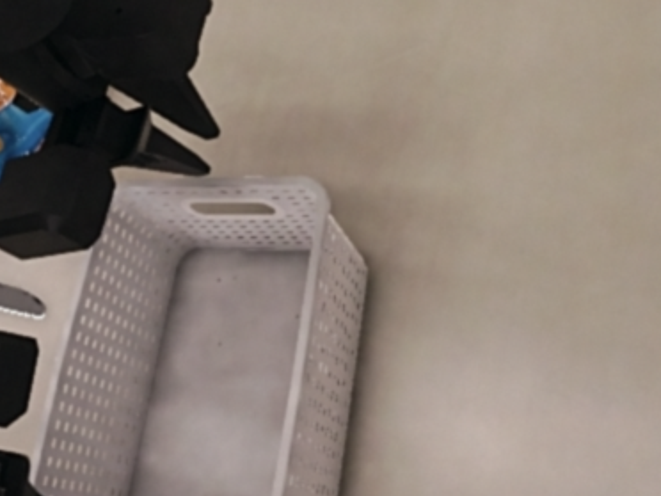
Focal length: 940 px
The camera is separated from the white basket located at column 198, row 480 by 21.9 in.
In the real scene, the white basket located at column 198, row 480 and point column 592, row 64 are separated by 13.2 in, point to point.
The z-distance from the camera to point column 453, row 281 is 21.5 in.
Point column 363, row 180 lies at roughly 23.2 in from the camera.
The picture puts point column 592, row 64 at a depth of 22.1 in.
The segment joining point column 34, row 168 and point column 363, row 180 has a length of 9.5 in.
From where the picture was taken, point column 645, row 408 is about 19.2 in away.
